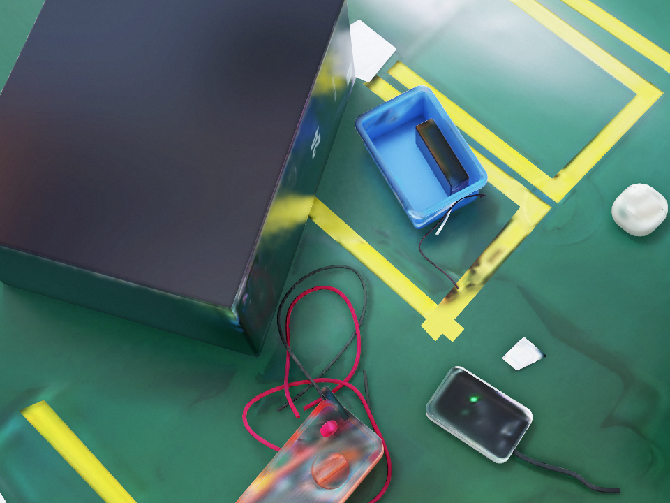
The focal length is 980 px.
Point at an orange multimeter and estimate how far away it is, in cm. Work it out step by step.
Pixel: (336, 453)
Edges: (283, 445), (349, 496)
Span in the image = √((349 - 283)² + (496 - 445)²) = 83 px
Real span ≈ 8.5 cm
Depth = focal length × real span / span in the image = 980 × 8.5 / 83 = 100.4 cm
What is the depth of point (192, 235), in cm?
97.5
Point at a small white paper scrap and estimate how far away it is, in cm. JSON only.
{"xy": [530, 351], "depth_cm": 106.6}
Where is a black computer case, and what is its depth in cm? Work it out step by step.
Pixel: (130, 217)
Edges: (5, 83), (316, 191)
Span in the image = √((316 - 5)² + (191 - 83)²) = 329 px
Real span ≈ 36.1 cm
Depth = focal length × real span / span in the image = 980 × 36.1 / 329 = 107.5 cm
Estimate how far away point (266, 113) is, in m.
1.017
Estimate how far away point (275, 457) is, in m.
1.015
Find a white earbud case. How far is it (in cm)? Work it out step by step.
Pixel: (631, 214)
Edges: (621, 227), (657, 192)
Span in the image = √((657 - 621)² + (227 - 192)²) = 50 px
Real span ≈ 5.5 cm
Depth = focal length × real span / span in the image = 980 × 5.5 / 50 = 107.8 cm
